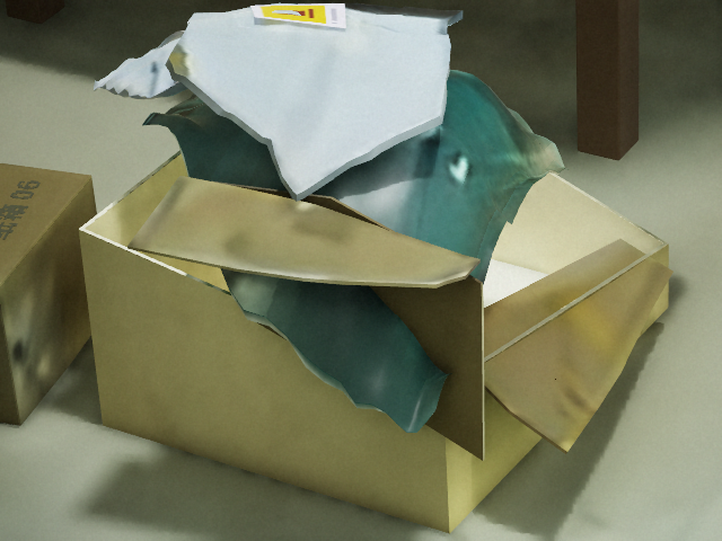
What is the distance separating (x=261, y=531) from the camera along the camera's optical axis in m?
2.493

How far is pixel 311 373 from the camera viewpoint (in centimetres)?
246.6

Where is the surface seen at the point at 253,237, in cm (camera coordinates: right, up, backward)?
(-8.8, 2.7, -233.9)

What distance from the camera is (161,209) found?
237.1cm

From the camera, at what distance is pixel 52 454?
2.605 meters

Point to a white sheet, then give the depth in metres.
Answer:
[377, 71], 2.465 metres

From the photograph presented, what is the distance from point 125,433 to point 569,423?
0.438m

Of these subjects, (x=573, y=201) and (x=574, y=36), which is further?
(x=574, y=36)

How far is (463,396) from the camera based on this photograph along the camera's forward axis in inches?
93.98

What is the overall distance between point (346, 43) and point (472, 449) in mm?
371

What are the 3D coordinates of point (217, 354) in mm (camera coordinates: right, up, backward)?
(-126, -74, -2515)

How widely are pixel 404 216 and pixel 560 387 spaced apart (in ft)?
0.674

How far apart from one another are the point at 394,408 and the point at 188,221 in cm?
22.8

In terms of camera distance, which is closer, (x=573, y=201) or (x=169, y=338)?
(x=169, y=338)

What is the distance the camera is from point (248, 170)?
8.020 ft

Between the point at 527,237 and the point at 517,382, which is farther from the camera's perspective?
the point at 527,237

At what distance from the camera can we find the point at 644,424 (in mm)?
2599

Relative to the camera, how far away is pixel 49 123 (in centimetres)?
313.0
